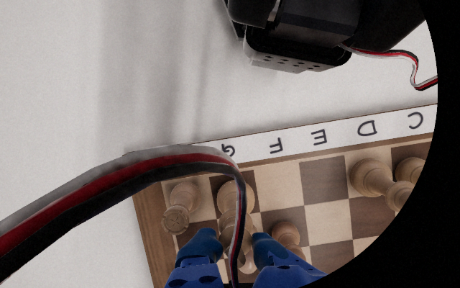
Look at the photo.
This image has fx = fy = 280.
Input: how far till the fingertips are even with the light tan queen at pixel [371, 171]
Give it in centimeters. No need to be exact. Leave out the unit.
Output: 5
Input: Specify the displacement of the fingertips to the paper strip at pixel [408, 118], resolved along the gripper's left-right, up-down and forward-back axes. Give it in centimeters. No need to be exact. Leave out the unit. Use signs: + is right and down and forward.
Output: +15, -7, +7
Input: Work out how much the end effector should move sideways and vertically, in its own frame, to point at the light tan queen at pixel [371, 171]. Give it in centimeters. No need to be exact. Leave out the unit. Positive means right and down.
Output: +12, -3
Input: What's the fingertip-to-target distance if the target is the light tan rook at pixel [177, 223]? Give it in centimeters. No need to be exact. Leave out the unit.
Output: 4
